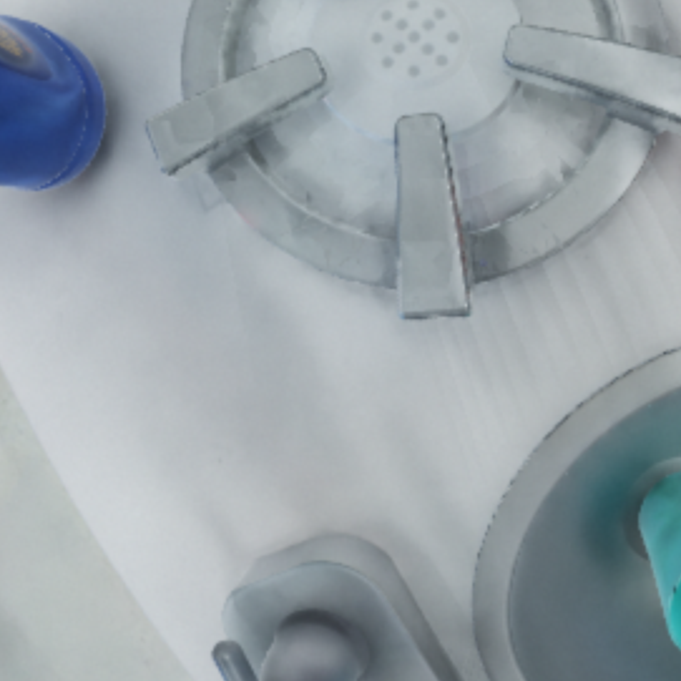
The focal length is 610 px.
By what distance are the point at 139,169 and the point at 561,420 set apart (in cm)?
14.4

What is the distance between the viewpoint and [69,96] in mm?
151

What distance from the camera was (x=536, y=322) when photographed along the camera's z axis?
0.16m

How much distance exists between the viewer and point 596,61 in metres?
0.12

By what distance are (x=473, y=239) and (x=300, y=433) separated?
0.247 feet

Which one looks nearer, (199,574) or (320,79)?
(320,79)

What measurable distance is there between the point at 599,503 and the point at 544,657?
6.3 cm

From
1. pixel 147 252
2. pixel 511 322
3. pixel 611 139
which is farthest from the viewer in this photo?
pixel 147 252

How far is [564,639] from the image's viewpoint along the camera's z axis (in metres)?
0.20

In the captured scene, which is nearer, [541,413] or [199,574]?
[541,413]

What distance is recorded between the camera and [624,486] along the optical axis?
216 millimetres

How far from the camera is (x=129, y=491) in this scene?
0.20 meters

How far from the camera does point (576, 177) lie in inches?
5.43

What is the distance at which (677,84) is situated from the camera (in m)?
0.12

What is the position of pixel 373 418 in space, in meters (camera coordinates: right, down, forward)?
(0.009, 0.022, 0.172)

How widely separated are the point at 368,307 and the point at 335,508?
61 mm

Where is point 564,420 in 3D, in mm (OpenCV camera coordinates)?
(61, 21, 157)

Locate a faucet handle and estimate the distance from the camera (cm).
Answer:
[305,677], 14.3 cm
